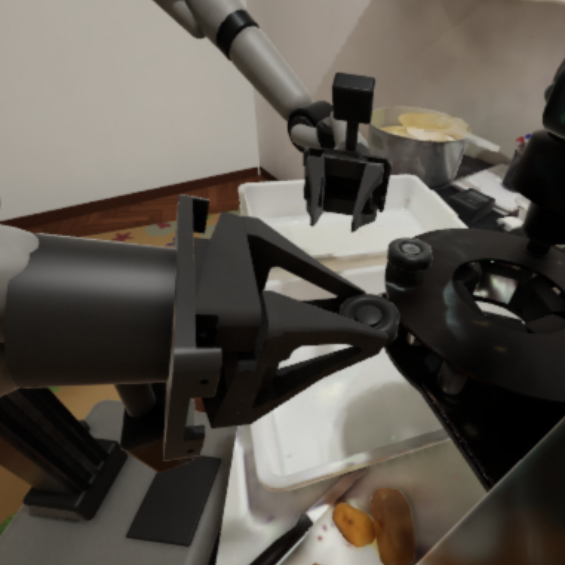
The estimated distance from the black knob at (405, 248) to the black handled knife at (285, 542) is 33.0 centimeters.
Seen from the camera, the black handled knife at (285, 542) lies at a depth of 35.9 centimeters.
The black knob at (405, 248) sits 25.2 centimeters from the camera.
